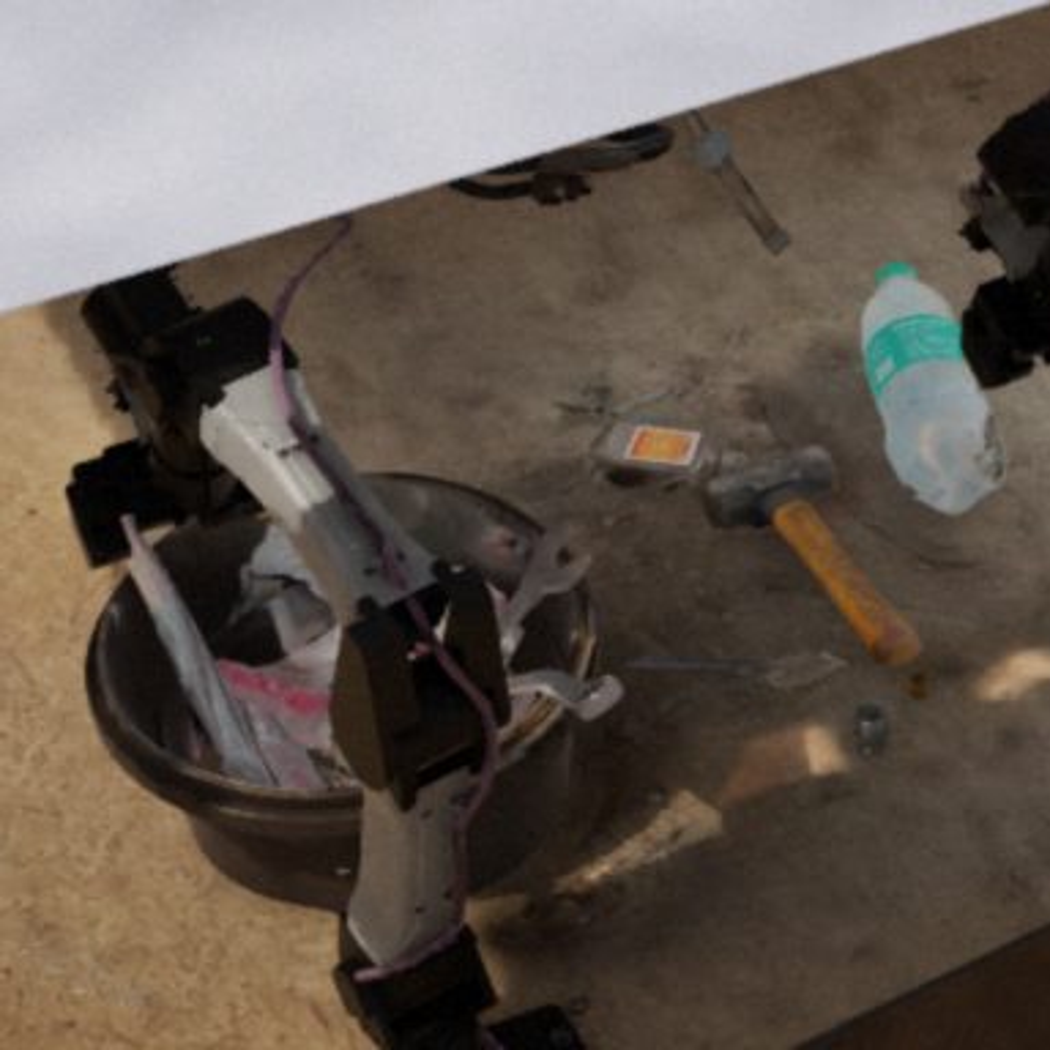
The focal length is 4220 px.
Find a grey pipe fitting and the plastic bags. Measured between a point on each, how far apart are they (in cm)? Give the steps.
Grey pipe fitting: at (873, 731), depth ≈ 301.5 cm
Plastic bags: at (296, 698), depth ≈ 299.9 cm
Difference in the image plane ≈ 41.2 cm
Depth difference = 301.5 - 299.9 = 1.6 cm
Straight-line distance = sqrt(difference in the image plane^2 + depth difference^2) = sqrt(41.2^2 + 1.6^2) = 41.2 cm
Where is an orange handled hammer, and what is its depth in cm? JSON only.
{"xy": [761, 501], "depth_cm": 322.5}
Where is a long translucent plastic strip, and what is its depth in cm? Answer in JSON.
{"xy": [220, 704], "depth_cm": 297.7}
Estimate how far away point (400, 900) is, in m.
2.627
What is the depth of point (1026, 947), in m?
2.837
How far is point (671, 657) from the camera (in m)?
3.126
